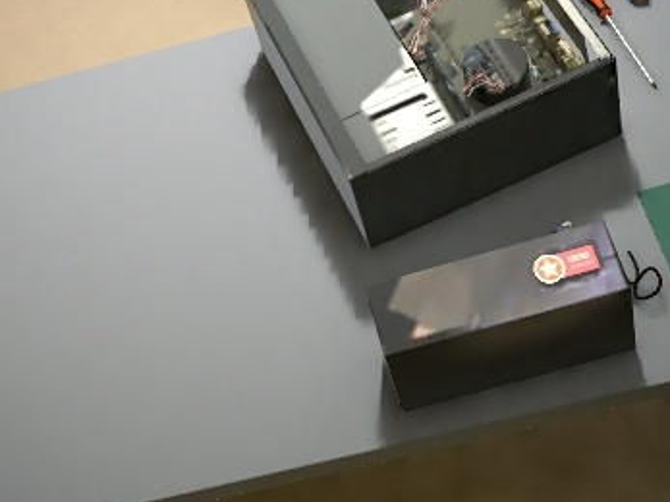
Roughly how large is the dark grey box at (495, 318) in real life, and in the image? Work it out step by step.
Physical size ≈ 30.0 cm
Edges: (382, 351), (629, 281)
Apparent size = √((629 - 382)² + (351 - 281)²) = 257 px
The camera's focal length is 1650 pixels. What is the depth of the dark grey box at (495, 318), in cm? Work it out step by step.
Distance from the camera = focal length × physical size / apparent size = 1650 × 30.0 / 257 = 192.6 cm
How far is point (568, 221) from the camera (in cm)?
216.8
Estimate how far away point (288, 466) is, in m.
2.070
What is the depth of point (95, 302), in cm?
229.4
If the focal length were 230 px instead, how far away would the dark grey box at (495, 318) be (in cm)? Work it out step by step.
Distance from the camera = focal length × physical size / apparent size = 230 × 30.0 / 257 = 26.8 cm
